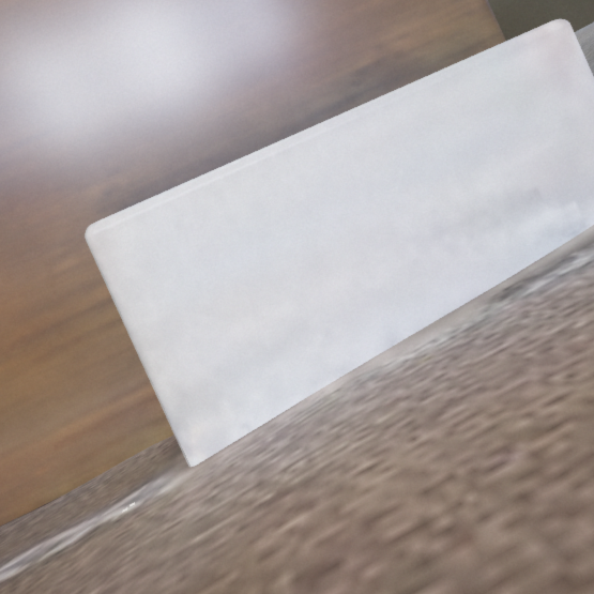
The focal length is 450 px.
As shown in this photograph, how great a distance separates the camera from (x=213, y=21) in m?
0.140

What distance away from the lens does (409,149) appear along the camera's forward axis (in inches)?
4.37

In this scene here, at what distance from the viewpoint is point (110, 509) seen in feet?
0.394

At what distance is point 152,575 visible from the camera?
79 mm

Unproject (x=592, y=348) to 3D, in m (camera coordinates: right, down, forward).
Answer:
(0.046, 0.006, 0.077)

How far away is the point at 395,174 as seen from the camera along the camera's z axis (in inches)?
4.40

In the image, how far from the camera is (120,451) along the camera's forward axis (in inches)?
6.31

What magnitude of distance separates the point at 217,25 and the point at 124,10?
33 millimetres

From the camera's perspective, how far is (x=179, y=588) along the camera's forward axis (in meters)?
0.071

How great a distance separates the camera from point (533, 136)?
116 mm

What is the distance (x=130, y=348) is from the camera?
6.10 inches

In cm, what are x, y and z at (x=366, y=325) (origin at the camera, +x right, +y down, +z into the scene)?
(1.7, 0.5, 11.8)

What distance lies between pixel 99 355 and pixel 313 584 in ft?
0.392

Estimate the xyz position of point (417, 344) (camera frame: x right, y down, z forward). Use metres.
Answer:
(0.028, 0.009, 0.112)

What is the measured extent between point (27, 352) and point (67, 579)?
81 millimetres
